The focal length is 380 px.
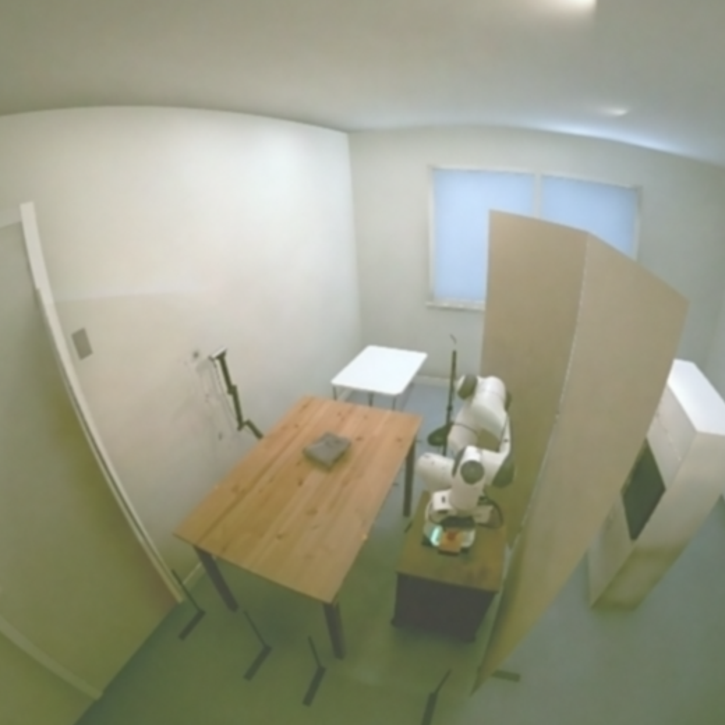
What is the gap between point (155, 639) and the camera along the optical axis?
1461 mm

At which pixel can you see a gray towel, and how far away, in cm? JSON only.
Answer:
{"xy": [324, 446], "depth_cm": 180.2}

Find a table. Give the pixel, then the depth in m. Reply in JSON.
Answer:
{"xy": [374, 368], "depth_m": 2.551}

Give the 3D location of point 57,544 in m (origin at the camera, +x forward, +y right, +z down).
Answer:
(1.044, -1.190, 0.697)

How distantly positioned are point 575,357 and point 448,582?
3.224 ft

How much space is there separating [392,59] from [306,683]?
2.671 metres

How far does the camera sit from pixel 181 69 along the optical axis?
0.930 m

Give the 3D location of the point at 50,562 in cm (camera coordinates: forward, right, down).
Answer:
(100.0, -121.5, 76.8)

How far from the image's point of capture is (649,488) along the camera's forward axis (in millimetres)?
1334

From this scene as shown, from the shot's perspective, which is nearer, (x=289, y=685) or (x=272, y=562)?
(x=272, y=562)

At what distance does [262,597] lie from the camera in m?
1.786

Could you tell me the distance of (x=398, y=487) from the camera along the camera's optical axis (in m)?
2.578

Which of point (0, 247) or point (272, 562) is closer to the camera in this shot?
point (0, 247)

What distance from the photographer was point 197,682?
1277 mm

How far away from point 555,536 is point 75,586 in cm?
185.2

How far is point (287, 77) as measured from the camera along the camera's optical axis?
49.92 inches

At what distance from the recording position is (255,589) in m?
1.835

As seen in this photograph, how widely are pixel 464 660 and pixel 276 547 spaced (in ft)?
3.678
